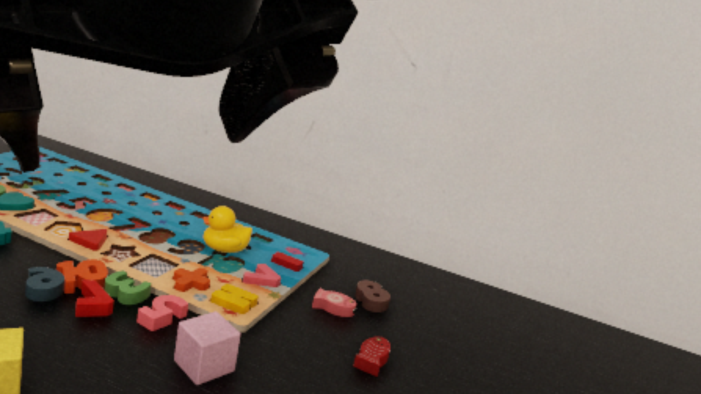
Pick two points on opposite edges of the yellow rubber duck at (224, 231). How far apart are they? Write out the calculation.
Real size ≈ 5.0 cm
Edges: (208, 216), (243, 249)
Size in pixels = √((243 - 208)² + (249 - 216)²) = 48 px
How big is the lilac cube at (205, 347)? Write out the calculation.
Real size ≈ 5.4 cm
Edges: (174, 358), (239, 336)
Size in pixels = √((239 - 174)² + (358 - 336)²) = 69 px
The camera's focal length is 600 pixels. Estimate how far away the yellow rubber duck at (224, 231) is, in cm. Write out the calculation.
Distance = focal length × real size / size in pixels = 600 × 5.0 / 48 = 62.5 cm
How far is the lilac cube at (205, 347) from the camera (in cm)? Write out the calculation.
Distance = focal length × real size / size in pixels = 600 × 5.4 / 69 = 47.0 cm
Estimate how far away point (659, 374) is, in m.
0.565
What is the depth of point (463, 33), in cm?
65.9
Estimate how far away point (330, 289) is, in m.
0.602
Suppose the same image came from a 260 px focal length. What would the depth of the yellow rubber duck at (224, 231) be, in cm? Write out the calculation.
Distance = focal length × real size / size in pixels = 260 × 5.0 / 48 = 27.1 cm
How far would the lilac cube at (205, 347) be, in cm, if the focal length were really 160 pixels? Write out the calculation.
Distance = focal length × real size / size in pixels = 160 × 5.4 / 69 = 12.5 cm
